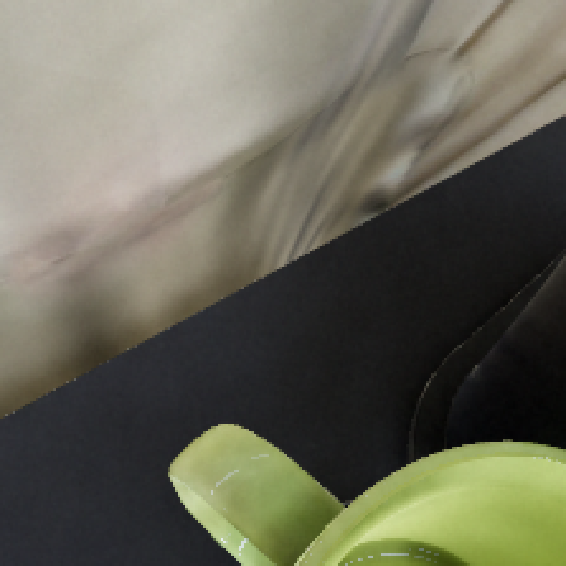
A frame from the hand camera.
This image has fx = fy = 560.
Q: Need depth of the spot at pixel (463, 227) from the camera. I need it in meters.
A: 0.293
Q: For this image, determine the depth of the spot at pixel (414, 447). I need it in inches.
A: 8.4
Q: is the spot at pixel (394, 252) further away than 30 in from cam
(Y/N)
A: N
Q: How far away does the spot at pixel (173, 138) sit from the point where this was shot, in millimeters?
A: 295
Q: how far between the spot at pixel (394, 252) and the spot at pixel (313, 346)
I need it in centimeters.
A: 6.9
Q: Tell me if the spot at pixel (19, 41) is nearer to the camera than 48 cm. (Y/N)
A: Y
